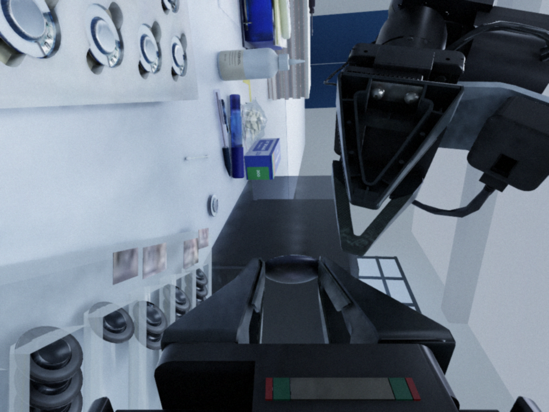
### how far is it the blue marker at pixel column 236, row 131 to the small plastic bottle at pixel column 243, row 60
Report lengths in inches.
4.4 inches

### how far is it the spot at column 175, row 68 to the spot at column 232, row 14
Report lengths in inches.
14.1 inches

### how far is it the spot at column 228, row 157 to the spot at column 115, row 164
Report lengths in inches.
10.5 inches

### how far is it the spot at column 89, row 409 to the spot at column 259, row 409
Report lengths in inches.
1.5 inches

